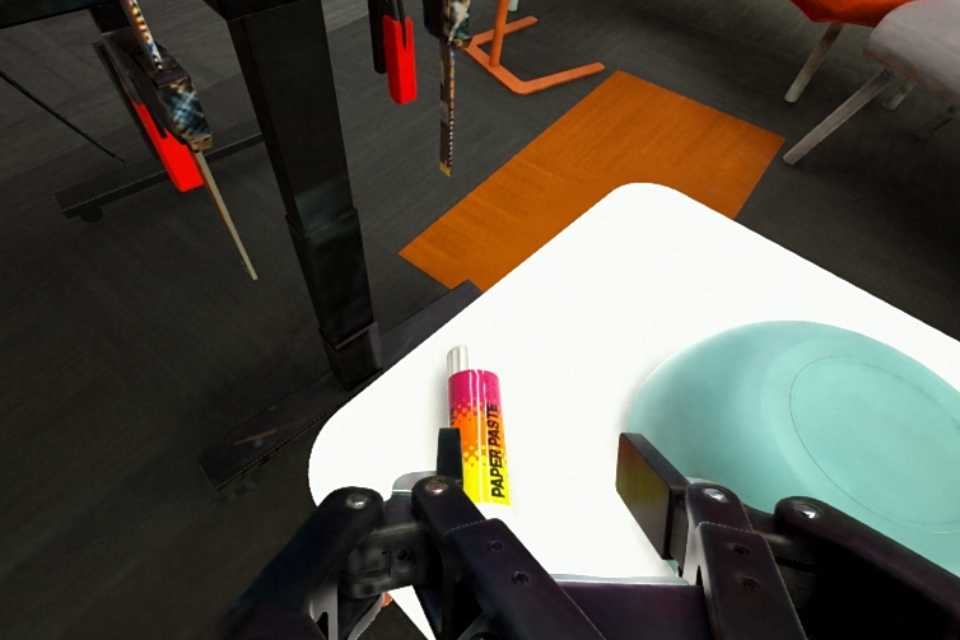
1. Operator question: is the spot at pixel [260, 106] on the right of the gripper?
no
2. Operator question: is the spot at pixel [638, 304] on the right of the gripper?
yes
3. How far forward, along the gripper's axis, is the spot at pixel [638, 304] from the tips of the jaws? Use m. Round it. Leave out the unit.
0.16
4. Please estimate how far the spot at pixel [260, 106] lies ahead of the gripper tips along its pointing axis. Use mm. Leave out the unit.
292
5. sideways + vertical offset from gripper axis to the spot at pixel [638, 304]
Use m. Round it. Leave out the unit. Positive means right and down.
[0.10, -0.03]
